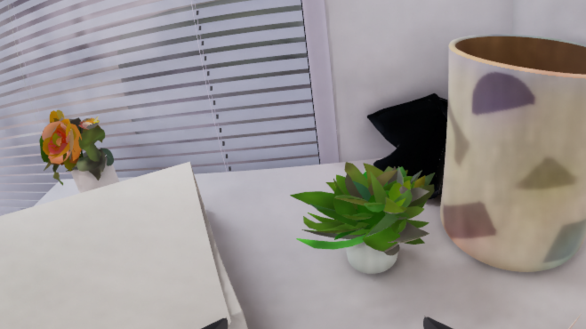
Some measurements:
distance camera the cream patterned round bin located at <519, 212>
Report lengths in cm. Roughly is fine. approx. 23 centimeters
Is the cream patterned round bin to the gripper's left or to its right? right
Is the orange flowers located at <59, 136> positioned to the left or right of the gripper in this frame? left
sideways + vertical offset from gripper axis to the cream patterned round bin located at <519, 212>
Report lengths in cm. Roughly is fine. right by 16 centimeters, up by 4 centimeters
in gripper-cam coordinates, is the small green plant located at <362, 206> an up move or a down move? up
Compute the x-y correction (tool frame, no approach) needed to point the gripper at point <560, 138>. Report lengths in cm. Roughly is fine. right by 17 centimeters, up by 9 centimeters
